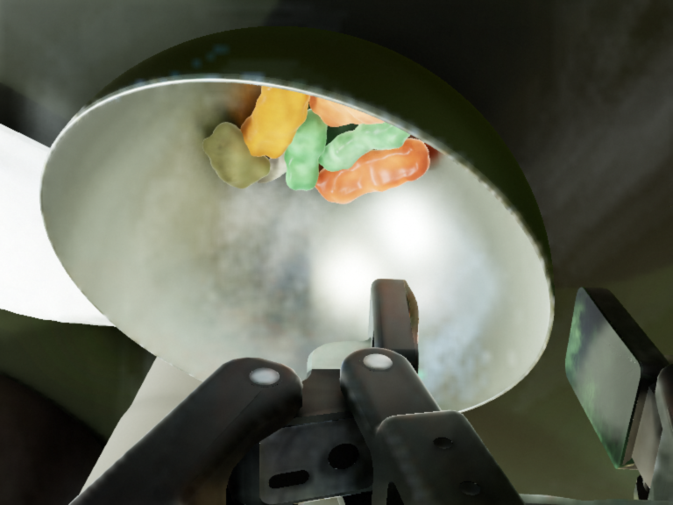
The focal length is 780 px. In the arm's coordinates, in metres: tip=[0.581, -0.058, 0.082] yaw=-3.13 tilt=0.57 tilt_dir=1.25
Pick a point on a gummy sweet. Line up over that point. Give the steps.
Gummy sweet: pixel (336, 188)
Going straight down, the gripper lands at: (501, 209)
Offset right in the picture ≈ -0.045 m
Offset up in the picture ≈ -0.016 m, ignoring height (the point only appears above the landing spot because of the viewpoint)
Picture right, in the arm's axes = (cos(yaw), sin(yaw)) = (cos(-3.13), sin(-3.13)) = (-1.000, -0.012)
Picture up, in the arm's axes = (-sin(yaw), cos(yaw)) = (0.012, -1.000)
Move = offset right × picture right + offset up × picture up = -0.045 × (-1.000, -0.012) + (-0.016) × (0.012, -1.000) = (0.045, 0.017) m
Goal = tip + move = (0.581, -0.058) + (0.045, 0.017) = (0.626, -0.041) m
Length of the move = √(0.045² + 0.017²) = 0.048 m
Lined up before the move (within 0.02 m)? 0.048 ≥ 0.02, so no
